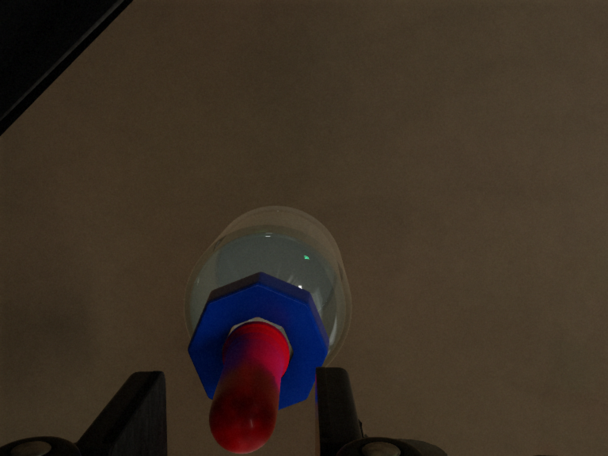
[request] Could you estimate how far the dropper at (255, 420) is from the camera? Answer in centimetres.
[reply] 12.3
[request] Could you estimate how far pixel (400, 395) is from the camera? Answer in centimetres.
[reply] 28.0
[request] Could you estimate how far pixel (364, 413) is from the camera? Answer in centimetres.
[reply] 28.2
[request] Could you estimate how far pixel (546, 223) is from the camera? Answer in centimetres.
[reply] 26.6
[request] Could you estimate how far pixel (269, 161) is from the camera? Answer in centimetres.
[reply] 26.7
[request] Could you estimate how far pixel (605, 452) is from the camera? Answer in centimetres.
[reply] 28.0
